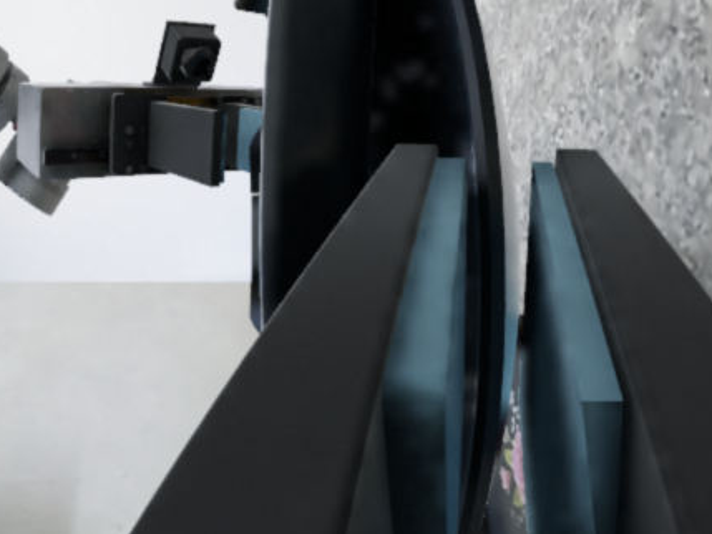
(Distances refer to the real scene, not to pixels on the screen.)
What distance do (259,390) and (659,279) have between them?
0.078 feet

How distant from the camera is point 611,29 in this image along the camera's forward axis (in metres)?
0.336

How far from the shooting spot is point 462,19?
63 mm

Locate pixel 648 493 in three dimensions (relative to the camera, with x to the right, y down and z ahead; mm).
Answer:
(12, 10, 25)

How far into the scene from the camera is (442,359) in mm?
33

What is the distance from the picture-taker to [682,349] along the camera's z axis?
1.18 inches

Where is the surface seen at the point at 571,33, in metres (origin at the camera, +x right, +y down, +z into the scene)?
(0.129, -0.144, 0.378)

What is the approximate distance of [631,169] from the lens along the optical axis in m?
0.326

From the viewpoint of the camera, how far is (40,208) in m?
0.476

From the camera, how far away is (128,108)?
30.1 centimetres

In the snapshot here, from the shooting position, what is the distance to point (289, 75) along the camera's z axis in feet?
0.289
